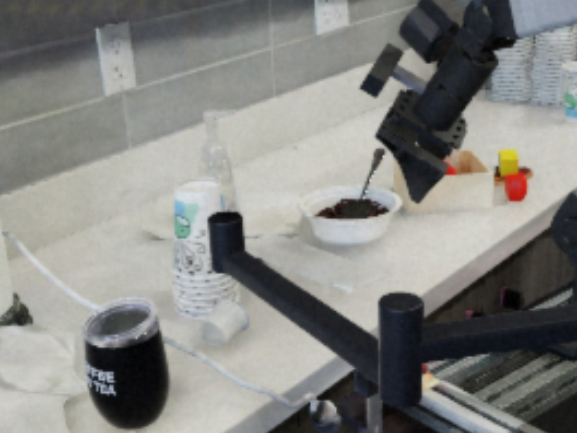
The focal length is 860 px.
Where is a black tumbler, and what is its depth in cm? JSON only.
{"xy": [123, 403], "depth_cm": 87.6}
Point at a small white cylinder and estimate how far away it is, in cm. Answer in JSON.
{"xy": [226, 313], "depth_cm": 105.1}
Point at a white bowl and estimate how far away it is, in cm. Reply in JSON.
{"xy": [352, 235], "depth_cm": 127.5}
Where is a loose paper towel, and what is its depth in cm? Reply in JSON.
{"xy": [22, 401], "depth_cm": 96.0}
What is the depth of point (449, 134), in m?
1.089
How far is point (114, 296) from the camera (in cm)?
121.8
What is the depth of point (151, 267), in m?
1.297
